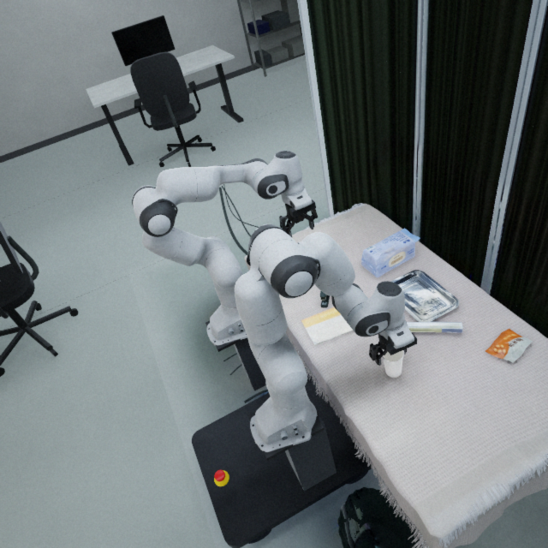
Q1. How far from the silver metal tray seen at (431,303) is the light purple tissue pack seen at (372,261)? No need to be exact.
A1. Approx. 1 foot.

Q2. How far from the camera would you say the surface at (267,449) is? No need to be exact.
A2. Approx. 4 feet.

Q3. I'd like the distance from the camera to the silver metal tray seen at (431,303). No need to be exact.
A3. Approx. 5 feet.

Q4. How far does the camera sit from the surface at (238,546)? No need to be exact.
A4. Approx. 6 feet.

Q5. Tell me whether the light purple tissue pack seen at (372,261) is closer to the camera than the surface at (299,208). True or false?
A5. False.

Q6. How much is the distance from the surface at (235,174) to the surface at (348,457)? No need to be exact.
A6. Approx. 4 feet.

Q7. Find the depth of the surface at (343,456). No need to be exact.
A7. Approx. 6 feet.

Q8. Would you say the surface at (348,457) sits under 3 feet away from the camera? True or false?
A8. False.

